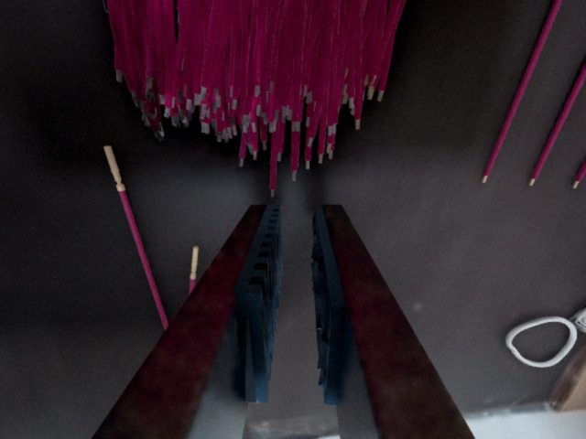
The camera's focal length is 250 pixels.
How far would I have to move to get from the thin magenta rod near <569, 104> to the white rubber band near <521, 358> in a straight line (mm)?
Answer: 143 mm
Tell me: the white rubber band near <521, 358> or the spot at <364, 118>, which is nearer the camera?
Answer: the spot at <364, 118>
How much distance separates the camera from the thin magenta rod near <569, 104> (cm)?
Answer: 9.3 cm
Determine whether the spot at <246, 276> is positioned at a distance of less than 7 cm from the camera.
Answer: yes
